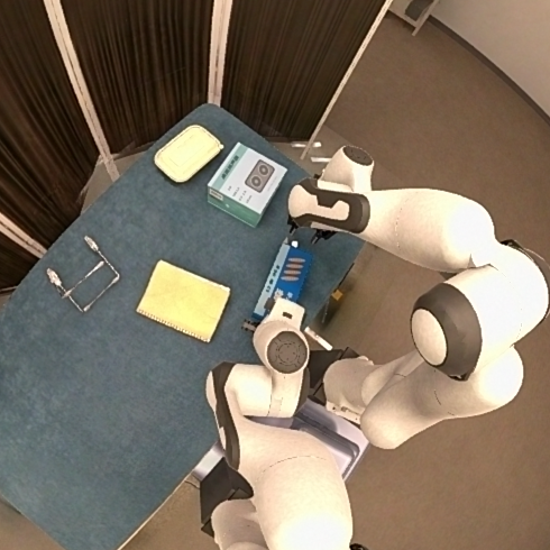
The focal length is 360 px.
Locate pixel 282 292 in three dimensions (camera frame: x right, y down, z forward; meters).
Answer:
(0.019, 0.046, 0.941)

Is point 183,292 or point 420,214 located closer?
point 420,214

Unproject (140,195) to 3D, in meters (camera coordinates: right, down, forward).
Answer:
(-0.388, -0.226, 0.961)

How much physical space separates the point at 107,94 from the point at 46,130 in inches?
12.58

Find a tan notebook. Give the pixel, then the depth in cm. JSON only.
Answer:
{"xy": [175, 289], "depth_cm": 90.7}

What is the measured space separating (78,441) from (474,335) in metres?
0.939

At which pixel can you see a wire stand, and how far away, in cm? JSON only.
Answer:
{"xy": [92, 245], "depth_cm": 84.4}

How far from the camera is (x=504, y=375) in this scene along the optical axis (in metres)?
0.368

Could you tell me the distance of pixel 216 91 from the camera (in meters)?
1.355

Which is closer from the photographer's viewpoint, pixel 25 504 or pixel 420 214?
pixel 420 214

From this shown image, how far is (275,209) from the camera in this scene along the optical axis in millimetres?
1041

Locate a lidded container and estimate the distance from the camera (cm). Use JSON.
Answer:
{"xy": [182, 148], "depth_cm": 96.6}

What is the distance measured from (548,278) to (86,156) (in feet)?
4.835

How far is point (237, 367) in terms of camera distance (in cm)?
62.0

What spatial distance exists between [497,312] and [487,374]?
9.6 cm

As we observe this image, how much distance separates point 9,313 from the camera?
80.4cm

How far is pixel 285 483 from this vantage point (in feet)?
1.123

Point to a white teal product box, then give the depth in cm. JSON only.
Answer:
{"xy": [241, 176], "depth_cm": 96.4}

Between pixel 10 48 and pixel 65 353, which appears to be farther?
pixel 65 353

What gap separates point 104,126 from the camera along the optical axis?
124.1 cm

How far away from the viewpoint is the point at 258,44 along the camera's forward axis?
1111 mm
